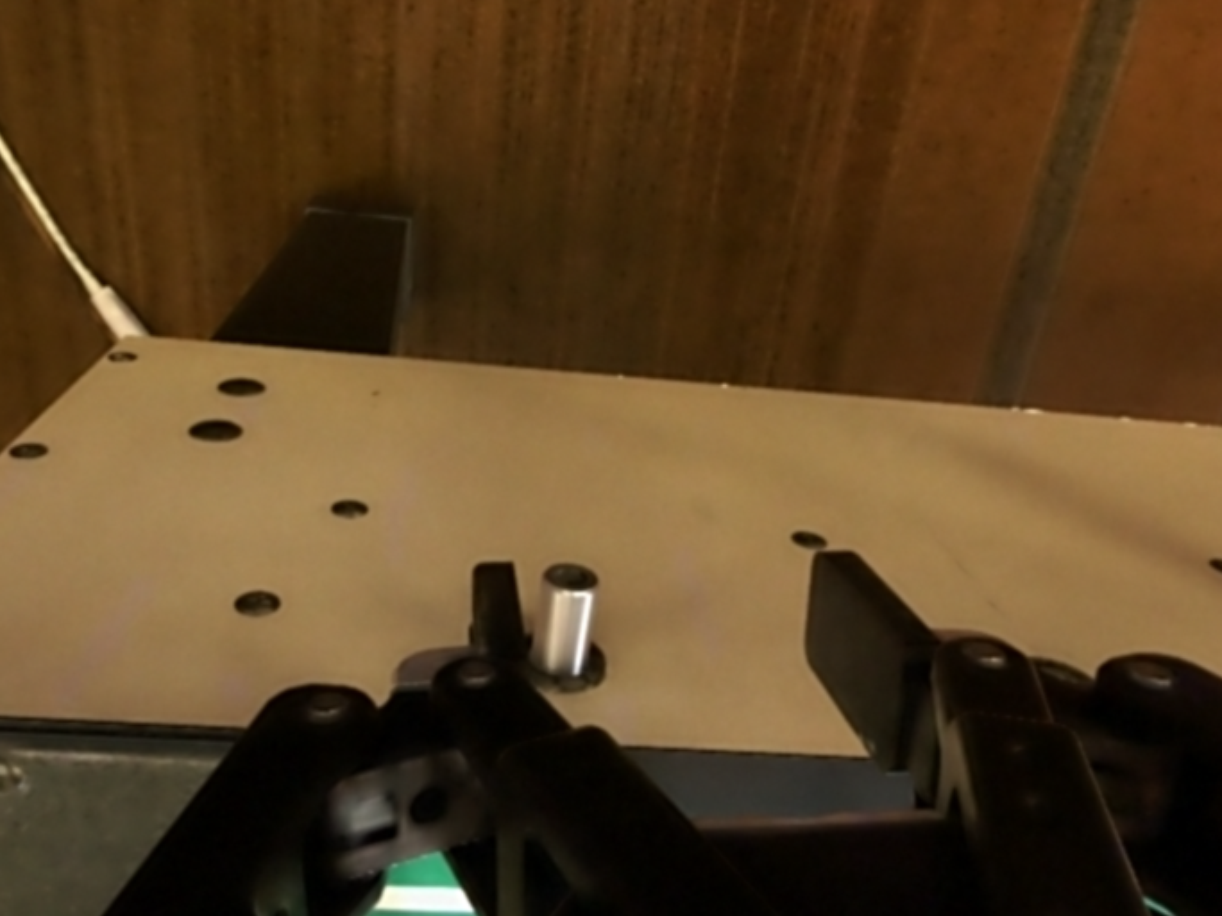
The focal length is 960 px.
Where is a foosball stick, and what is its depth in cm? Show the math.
Pixel: (571, 585)
Edges: (558, 674), (572, 563)
Apparent size = √((572 - 558)² + (674 - 563)²) = 112 px
Real size ≈ 3.0 cm
Depth = focal length · real size / apparent size = 960 · 3.0 / 112 = 25.7 cm
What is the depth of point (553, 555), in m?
0.33
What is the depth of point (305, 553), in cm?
31.0
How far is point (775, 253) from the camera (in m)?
1.05
